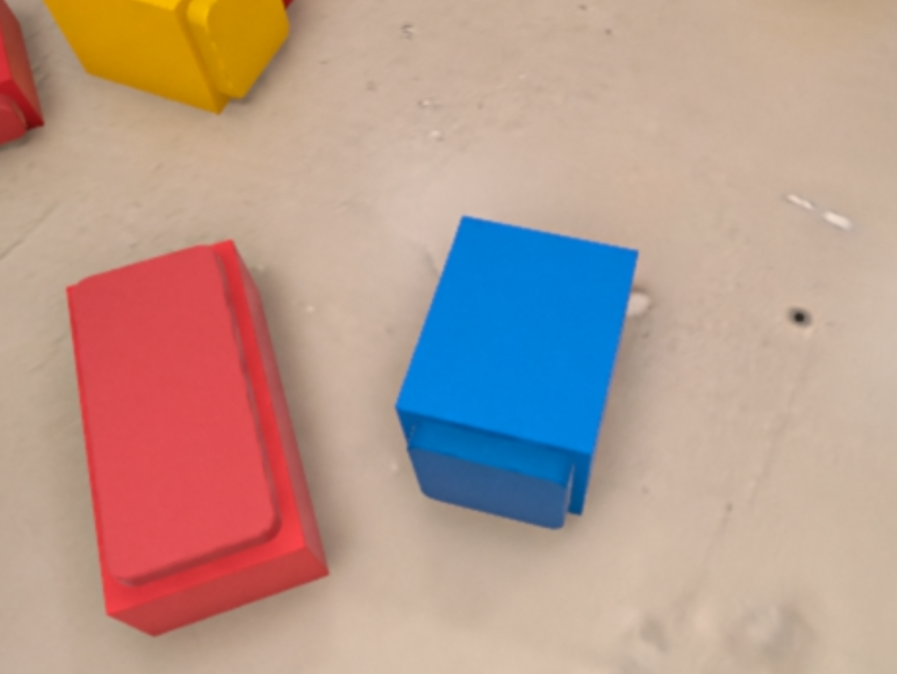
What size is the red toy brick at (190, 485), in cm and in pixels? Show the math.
Physical size ≈ 6.5 cm
Edges: (135, 263), (222, 613)
Size in the image = sqrt((222 - 135)^2 + (613 - 263)^2) = 361 px
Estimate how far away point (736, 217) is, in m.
0.19
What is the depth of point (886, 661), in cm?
14.8
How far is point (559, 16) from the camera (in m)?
0.23
